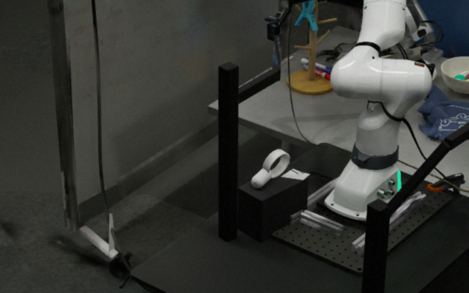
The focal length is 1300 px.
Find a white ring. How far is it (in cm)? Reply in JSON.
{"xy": [259, 179], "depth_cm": 332.8}
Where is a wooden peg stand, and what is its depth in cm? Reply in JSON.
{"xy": [299, 82], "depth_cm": 423.9}
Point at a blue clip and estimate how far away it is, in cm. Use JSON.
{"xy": [309, 14], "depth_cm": 409.9}
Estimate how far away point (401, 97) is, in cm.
329.7
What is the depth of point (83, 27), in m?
4.38
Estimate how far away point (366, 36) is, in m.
3.32
